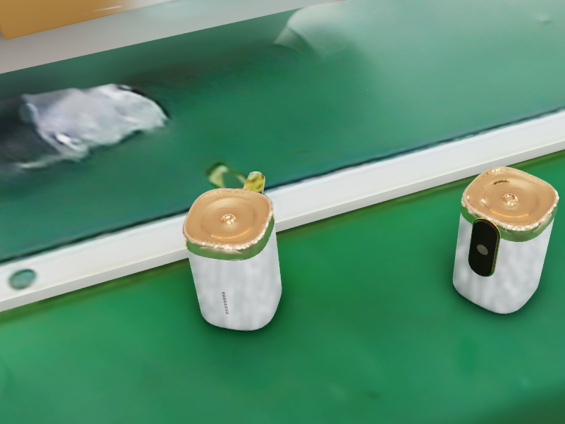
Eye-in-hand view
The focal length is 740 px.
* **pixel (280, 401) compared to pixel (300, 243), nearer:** pixel (280, 401)
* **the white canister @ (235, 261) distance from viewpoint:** 41.7 centimetres
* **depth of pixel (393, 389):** 42.2 centimetres
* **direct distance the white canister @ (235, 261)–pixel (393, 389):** 11.6 centimetres
